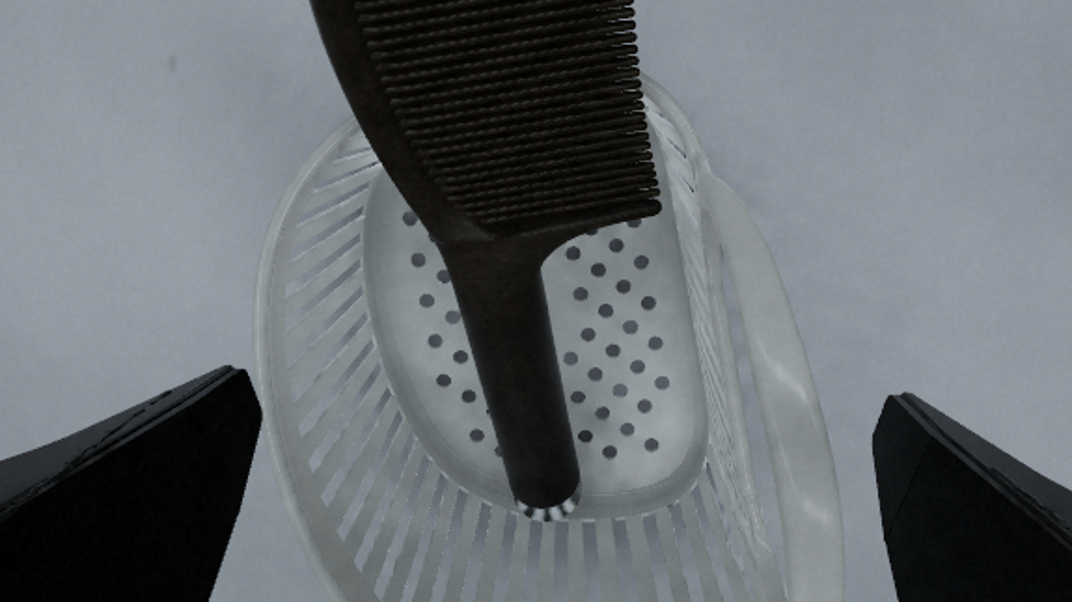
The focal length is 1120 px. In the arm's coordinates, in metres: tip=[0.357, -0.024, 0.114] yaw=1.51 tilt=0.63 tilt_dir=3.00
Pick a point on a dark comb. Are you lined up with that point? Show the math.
Dark comb: at (504, 116)
Spot straight below the gripper: (559, 243)
Gap right in the picture ≈ -0.011 m
Gap up in the picture ≈ 0.026 m
Picture right, in the arm's axes = (cos(yaw), sin(yaw)) = (cos(1.51), sin(1.51)) = (0.061, 0.998)
Picture up, in the arm's axes = (-sin(yaw), cos(yaw)) = (-0.998, 0.061)
Move = gap right × picture right + gap up × picture up = -0.011 × (0.061, 0.998) + 0.026 × (-0.998, 0.061) = (-0.027, -0.009) m
Goal = tip + move = (0.357, -0.024) + (-0.027, -0.009) = (0.330, -0.033) m
Distance to move = √((-0.027)² + (-0.009)²) = 0.028 m
Lined up (within 0.02 m)? 0.028 ≥ 0.02, so no
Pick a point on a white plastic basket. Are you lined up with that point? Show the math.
White plastic basket: at (679, 315)
Spot straight below the gripper: (559, 243)
Gap right in the picture ≈ 0.033 m
Gap up in the picture ≈ -0.035 m
Picture right, in the arm's axes = (cos(yaw), sin(yaw)) = (cos(1.51), sin(1.51)) = (0.061, 0.998)
Picture up, in the arm's axes = (-sin(yaw), cos(yaw)) = (-0.998, 0.061)
Move = gap right × picture right + gap up × picture up = 0.033 × (0.061, 0.998) + (-0.035) × (-0.998, 0.061) = (0.037, 0.031) m
Goal = tip + move = (0.357, -0.024) + (0.037, 0.031) = (0.394, 0.007) m
Distance to move = √(0.037² + 0.031²) = 0.048 m
Lined up (within 0.02 m)? 0.048 ≥ 0.02, so no
